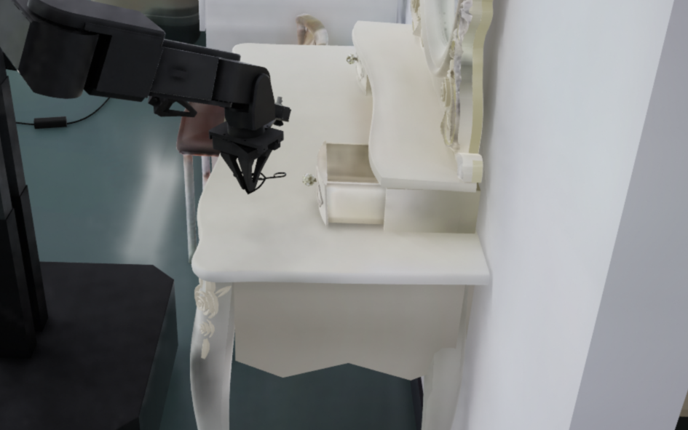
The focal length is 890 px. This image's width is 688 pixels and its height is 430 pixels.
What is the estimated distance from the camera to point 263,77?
131.4 cm

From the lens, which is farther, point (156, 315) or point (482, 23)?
point (156, 315)

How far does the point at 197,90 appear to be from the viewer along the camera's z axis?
1235mm

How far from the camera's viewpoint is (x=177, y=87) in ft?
3.98

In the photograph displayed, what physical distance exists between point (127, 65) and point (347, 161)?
0.55 metres

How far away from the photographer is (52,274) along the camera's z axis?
7.184 feet

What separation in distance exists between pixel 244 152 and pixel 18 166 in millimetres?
687

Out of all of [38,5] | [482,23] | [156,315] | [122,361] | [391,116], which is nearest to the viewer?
[38,5]

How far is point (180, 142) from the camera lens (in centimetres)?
248.3

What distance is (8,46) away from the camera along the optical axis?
3.588 feet

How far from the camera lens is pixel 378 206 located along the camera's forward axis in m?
1.48

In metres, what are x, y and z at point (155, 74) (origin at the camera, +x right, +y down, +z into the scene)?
(-0.249, -0.185, 1.172)

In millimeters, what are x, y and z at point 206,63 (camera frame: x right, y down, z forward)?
(-191, -210, 1232)

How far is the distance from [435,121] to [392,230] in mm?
259

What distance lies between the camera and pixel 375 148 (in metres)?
1.51

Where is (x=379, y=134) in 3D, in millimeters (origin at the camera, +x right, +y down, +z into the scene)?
(63, -142, 1559)

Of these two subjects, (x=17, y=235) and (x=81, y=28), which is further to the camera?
(x=17, y=235)

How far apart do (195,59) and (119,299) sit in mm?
1043

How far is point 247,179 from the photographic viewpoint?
1394mm

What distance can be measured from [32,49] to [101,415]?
0.95 meters

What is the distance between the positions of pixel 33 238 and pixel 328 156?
74.0cm

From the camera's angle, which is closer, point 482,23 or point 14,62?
point 14,62

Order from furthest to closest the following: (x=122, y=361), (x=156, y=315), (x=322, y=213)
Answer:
(x=156, y=315) > (x=122, y=361) > (x=322, y=213)
